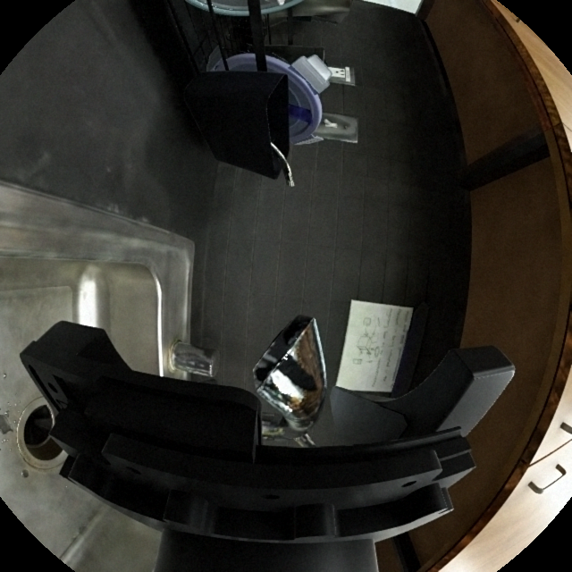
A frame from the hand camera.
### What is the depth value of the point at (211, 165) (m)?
about 0.395 m

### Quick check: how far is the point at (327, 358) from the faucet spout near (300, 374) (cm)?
about 32.8 cm

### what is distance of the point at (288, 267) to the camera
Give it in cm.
about 43.4 cm

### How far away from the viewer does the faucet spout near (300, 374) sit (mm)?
about 132 mm

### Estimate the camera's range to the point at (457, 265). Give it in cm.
about 41.8 cm

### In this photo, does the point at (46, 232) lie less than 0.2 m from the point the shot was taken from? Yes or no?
yes

